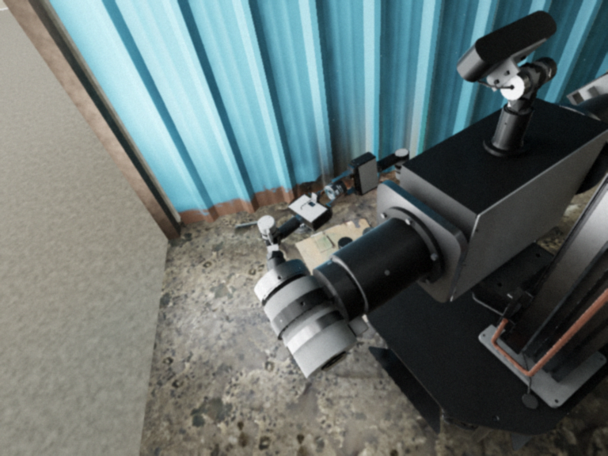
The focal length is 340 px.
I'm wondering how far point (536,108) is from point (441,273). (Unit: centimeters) 37.6 cm.
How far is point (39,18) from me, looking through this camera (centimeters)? 96.4 cm.
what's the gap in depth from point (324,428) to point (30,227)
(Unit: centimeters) 89.4 cm.
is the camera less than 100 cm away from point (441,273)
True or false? True.
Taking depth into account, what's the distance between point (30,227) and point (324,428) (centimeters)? 192.5 cm.
